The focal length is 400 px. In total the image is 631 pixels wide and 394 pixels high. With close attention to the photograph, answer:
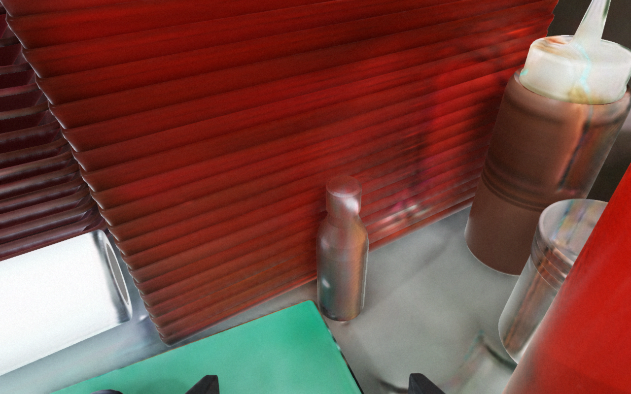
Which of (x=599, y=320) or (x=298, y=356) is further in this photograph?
(x=298, y=356)

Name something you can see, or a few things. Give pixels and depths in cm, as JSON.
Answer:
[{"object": "bottle", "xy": [341, 276], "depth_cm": 24.7}]

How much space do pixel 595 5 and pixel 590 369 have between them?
197 millimetres

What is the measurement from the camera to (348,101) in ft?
0.72

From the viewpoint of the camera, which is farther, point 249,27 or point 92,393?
point 92,393

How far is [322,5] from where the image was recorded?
0.594 feet

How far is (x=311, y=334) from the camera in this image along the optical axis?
0.25 meters

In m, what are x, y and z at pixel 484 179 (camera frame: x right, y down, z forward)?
(0.121, -0.013, 0.289)

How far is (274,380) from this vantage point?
0.23m

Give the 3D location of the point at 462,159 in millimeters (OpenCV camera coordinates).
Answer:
(113, -29, 310)

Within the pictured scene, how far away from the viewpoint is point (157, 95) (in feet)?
0.55

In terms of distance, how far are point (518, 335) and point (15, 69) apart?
0.33 meters

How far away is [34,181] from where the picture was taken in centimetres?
25.9

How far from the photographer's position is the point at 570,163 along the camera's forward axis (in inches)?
9.43

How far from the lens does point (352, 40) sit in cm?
20.1

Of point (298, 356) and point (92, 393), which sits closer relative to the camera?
point (92, 393)

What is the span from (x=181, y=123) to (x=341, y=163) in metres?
0.10

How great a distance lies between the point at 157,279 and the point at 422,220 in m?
0.21
